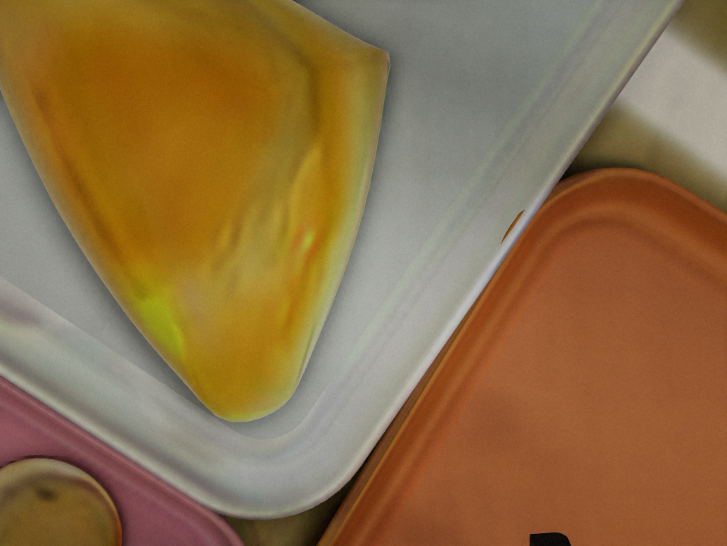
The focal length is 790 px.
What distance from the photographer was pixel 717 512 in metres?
0.229

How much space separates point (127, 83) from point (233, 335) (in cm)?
6.2

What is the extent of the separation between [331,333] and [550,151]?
0.255ft

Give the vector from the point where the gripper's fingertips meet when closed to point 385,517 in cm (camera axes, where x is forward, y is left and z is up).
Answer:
(5.7, 0.0, -0.2)

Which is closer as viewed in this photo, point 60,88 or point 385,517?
point 60,88

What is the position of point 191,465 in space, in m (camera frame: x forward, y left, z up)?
(0.215, 0.047, -0.052)

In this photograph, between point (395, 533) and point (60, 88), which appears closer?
point (60, 88)

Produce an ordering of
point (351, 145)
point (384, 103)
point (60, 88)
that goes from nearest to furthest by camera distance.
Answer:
point (60, 88) < point (351, 145) < point (384, 103)

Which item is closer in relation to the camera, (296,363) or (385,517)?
(296,363)

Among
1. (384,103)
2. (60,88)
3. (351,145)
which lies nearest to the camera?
(60,88)

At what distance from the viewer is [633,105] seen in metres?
0.223

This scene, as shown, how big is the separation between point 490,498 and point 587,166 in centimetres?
9.9

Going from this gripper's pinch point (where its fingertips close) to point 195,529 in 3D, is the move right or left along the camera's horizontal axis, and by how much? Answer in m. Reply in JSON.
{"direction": "left", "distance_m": 0.054}

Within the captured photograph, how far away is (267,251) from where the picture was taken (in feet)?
0.613

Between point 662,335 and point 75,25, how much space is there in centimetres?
17.3

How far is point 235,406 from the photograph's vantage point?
19.9 centimetres

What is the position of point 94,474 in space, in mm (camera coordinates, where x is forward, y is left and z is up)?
(224, 76, -57)

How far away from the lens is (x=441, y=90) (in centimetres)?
21.8

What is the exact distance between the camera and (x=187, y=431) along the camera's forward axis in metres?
0.221

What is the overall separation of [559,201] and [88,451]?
145 mm

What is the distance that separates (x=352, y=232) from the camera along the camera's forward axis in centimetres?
21.1

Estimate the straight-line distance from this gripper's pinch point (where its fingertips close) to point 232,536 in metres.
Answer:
0.059

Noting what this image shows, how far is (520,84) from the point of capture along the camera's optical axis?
219mm

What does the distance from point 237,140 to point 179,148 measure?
13 millimetres

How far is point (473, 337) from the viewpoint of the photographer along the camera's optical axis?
0.711ft

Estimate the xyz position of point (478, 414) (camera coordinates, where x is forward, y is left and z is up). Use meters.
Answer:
(0.225, -0.033, -0.040)
